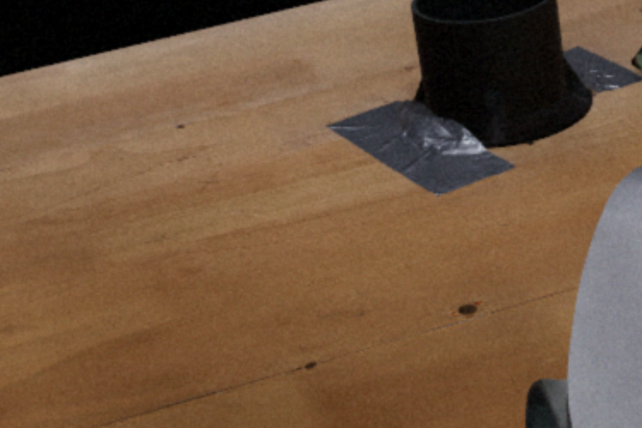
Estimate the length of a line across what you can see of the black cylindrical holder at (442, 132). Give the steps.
Actual size ≈ 12.9 cm
Opposite edges: (363, 150), (559, 17)
Size in pixels = √((559 − 363)² + (150 − 17)²) = 237 px
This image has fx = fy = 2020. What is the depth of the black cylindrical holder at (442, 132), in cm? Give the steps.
Distance = focal length × actual size ÷ size in pixels = 2020 × 12.9 ÷ 237 = 109.9 cm
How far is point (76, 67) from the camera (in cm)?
125.5
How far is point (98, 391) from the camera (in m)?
0.891
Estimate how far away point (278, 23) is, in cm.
129.0
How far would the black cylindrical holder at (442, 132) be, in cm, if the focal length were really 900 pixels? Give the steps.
Distance = focal length × actual size ÷ size in pixels = 900 × 12.9 ÷ 237 = 49.0 cm
